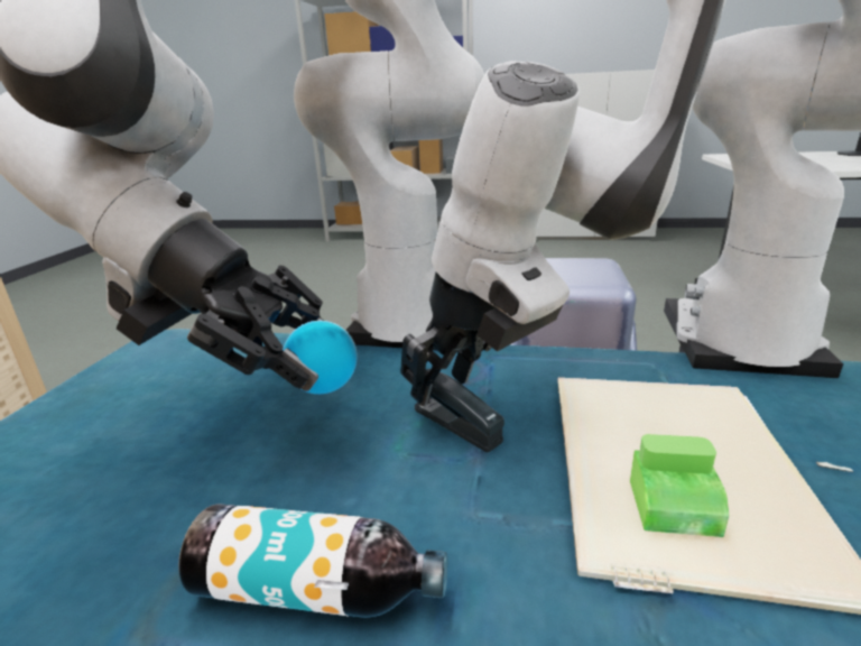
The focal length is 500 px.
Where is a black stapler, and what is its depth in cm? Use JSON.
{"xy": [448, 396], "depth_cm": 54.7}
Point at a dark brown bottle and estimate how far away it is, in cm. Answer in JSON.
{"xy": [354, 559], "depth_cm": 34.1}
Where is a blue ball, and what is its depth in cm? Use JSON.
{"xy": [322, 343], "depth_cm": 43.1}
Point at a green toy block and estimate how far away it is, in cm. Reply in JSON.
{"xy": [658, 470], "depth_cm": 43.0}
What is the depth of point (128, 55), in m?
0.332
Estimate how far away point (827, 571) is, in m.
0.377
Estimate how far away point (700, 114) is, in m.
0.613
